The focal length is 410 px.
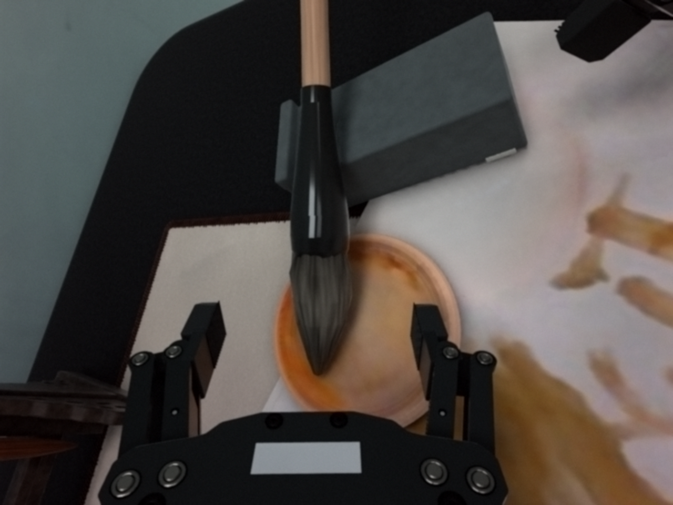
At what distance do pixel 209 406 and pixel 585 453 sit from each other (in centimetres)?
20.1

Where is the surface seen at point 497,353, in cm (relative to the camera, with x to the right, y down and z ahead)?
(6.9, 4.4, 17.8)

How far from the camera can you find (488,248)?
0.636 feet

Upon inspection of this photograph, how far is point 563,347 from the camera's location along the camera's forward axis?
165mm

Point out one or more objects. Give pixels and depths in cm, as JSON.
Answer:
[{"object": "hanging brush", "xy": [20, 447], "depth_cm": 22.6}, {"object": "grey block", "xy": [381, 109], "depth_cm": 20.6}]

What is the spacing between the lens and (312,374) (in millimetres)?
220

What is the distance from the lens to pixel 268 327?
25.2 cm

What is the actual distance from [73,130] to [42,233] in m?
0.114

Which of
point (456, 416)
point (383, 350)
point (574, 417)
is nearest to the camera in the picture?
point (574, 417)

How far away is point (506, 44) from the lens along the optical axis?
229 millimetres

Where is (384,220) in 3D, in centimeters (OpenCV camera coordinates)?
(2.7, -1.8, 22.9)

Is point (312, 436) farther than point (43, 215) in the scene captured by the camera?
No

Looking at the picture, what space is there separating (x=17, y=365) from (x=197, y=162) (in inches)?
10.70

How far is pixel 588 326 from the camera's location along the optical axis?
0.535 ft

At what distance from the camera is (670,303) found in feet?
0.498

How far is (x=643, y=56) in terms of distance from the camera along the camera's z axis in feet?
0.612

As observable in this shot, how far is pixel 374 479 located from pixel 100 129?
0.498m

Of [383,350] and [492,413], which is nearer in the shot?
[492,413]
